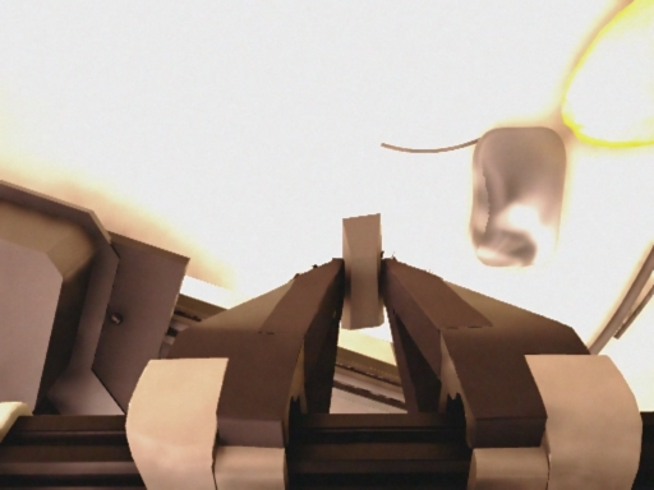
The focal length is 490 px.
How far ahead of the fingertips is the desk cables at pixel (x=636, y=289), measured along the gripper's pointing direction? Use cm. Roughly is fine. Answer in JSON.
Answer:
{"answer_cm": 17}
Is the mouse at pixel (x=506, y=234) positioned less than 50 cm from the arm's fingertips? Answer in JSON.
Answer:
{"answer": true}
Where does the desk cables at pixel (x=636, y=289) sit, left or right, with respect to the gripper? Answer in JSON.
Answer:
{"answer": "right"}
